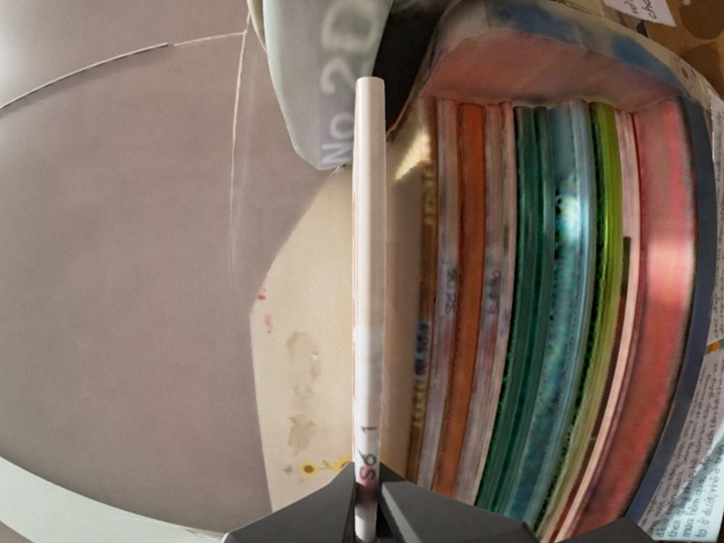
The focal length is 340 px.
(1) Tell me how far into the scene the greyish-pink notebook at (496, 281) sits, measured from the camera. Answer in centimetres. Digits only.
Solution: 12.0
(2) camera to the turquoise textbook at (574, 300) distance pls
Answer in centimetres. Digits only.
Solution: 10.4
(3) Checking: how far is the turquoise textbook at (574, 300) from the dark teal notebook at (543, 318) (centimetres)? Digits only.
Solution: 1.7
(4) Which has the lower depth value, the spot at pixel (562, 215) or the spot at pixel (382, 165)?
Solution: spot at pixel (382, 165)
(5) What's the camera depth reading for the thin pale pink book at (622, 354) (centimetres)? Digits only.
Solution: 10.5
